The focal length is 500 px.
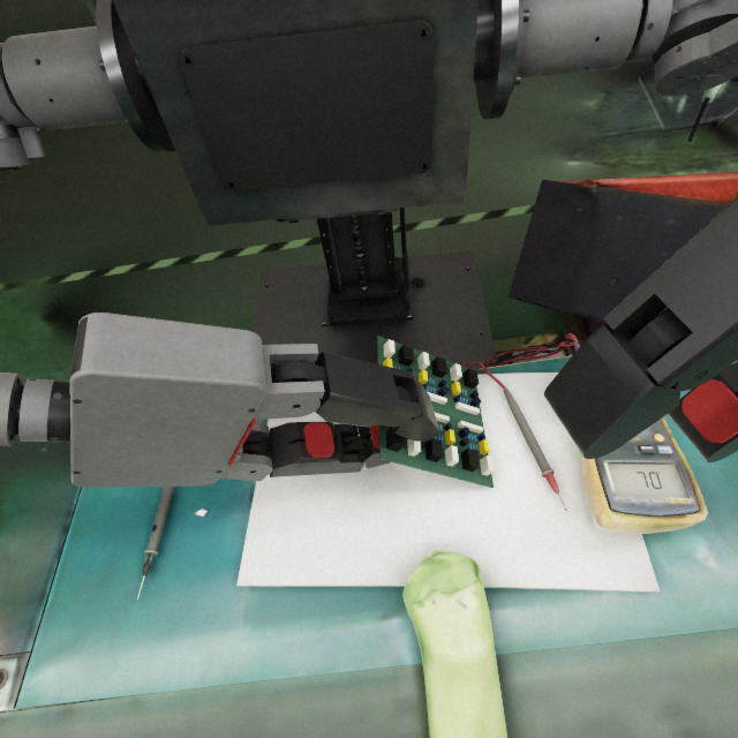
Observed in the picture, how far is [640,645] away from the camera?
412mm

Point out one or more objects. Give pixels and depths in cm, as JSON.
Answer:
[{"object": "light green cylinder", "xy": [465, 700], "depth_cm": 36.7}, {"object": "grey probe", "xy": [157, 526], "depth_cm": 50.1}, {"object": "red-tipped probe", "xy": [543, 467], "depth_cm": 49.5}]

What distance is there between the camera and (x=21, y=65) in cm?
52.5

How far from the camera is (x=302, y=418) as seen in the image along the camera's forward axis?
569 mm

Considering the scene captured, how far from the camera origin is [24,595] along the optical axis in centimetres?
48.5

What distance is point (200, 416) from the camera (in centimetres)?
34.4

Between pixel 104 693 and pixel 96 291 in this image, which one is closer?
pixel 104 693

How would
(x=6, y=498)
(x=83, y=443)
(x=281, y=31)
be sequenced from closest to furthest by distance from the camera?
(x=83, y=443), (x=281, y=31), (x=6, y=498)

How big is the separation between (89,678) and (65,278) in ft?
6.181

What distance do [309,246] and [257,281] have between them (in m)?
0.253

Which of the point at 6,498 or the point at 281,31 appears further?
the point at 6,498

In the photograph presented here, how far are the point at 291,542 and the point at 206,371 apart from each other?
24.0 cm

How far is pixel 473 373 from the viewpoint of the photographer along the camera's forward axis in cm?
56.1

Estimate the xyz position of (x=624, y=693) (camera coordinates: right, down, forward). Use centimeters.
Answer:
(20.0, 25.4, 39.3)

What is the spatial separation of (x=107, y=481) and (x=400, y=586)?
0.266 metres

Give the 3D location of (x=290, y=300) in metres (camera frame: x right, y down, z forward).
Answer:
(-0.181, -0.157, 1.153)

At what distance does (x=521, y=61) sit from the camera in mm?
520

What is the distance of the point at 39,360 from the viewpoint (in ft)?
5.560
